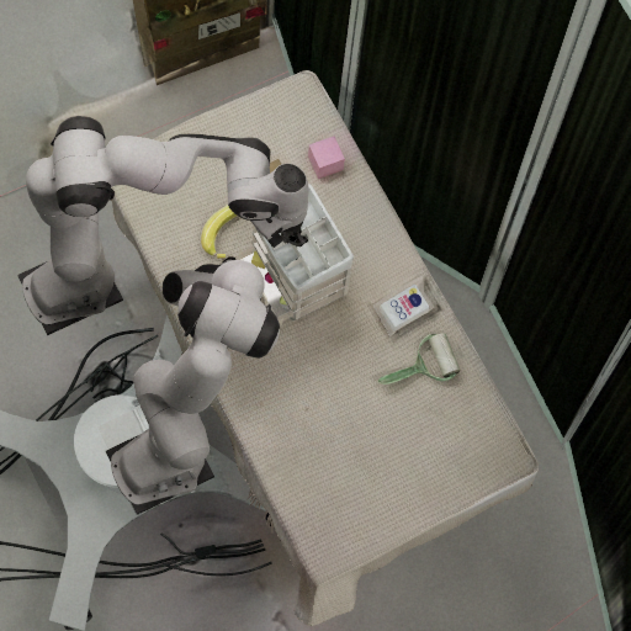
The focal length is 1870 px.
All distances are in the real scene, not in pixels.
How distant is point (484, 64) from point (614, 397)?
0.901 metres

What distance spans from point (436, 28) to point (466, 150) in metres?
0.491

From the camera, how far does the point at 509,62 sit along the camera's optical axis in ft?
13.777

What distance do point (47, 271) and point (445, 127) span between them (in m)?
1.051

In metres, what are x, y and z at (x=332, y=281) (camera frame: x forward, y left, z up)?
(4.465, -0.040, 0.081)

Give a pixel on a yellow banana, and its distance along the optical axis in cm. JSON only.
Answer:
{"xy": [212, 228], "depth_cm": 460.3}

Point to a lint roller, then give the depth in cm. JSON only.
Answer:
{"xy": [419, 366], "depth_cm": 453.3}

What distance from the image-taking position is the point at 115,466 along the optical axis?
4405 mm

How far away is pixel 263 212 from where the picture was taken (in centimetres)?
409.9

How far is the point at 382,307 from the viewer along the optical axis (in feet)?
14.935

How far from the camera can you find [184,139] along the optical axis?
4.011m

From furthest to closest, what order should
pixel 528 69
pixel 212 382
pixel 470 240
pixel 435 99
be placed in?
1. pixel 470 240
2. pixel 435 99
3. pixel 528 69
4. pixel 212 382

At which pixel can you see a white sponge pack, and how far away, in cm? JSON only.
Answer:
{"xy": [392, 312], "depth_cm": 454.7}

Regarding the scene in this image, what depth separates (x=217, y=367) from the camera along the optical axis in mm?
3863

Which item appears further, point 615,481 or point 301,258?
point 615,481

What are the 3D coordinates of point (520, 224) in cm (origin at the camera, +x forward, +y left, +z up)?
(476.6, -52.3, 23.1)

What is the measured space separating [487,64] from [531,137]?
234 millimetres

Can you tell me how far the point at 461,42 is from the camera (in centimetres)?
426.7

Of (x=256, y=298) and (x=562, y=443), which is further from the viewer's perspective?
(x=562, y=443)

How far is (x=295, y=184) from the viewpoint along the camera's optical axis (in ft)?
13.319

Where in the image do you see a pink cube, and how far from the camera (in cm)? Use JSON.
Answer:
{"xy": [321, 153], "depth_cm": 464.8}
